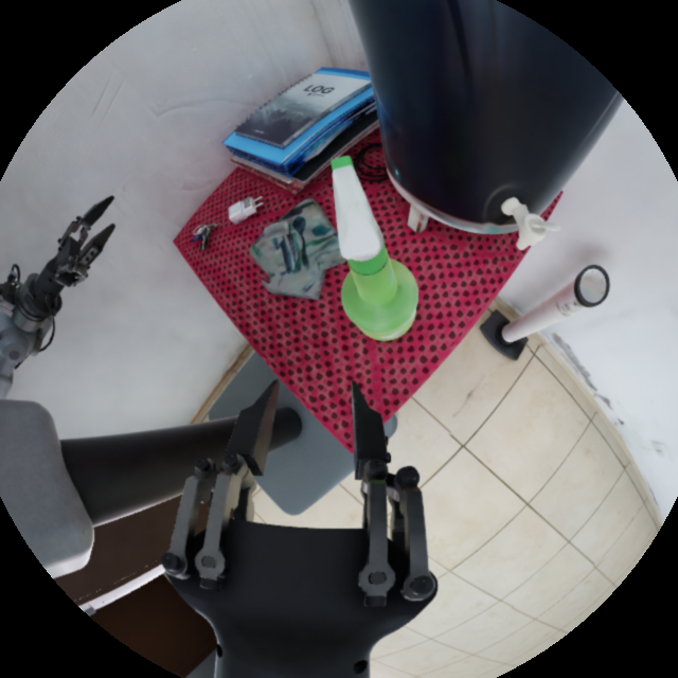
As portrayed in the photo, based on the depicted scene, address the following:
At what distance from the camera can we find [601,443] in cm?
71.8

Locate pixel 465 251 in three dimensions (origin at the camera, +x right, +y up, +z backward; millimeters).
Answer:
(180, 124, -322)

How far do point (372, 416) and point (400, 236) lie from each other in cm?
30.5

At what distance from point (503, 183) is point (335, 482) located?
90.3cm

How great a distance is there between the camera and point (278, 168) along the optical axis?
0.36 meters

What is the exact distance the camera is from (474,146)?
0.14 meters

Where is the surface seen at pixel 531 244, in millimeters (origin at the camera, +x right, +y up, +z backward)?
(193, 95, -195)

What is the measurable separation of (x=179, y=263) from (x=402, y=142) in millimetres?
641

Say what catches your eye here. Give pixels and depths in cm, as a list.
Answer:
- white tube [509,336]: 82.9 cm
- green spray bottle [381,316]: 25.0 cm
- blue folder [281,158]: 33.2 cm
- grey spiral notebook [295,106]: 33.7 cm

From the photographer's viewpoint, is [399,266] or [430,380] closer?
[399,266]

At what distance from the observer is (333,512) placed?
1016 millimetres

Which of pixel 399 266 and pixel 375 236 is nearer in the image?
pixel 375 236

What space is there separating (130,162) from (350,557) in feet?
2.11

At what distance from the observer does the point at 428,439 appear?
97.1cm

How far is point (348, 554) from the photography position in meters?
0.06

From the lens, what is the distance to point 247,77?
0.33 meters

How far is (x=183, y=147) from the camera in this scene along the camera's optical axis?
374 mm

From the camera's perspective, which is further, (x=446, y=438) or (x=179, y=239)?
(x=446, y=438)
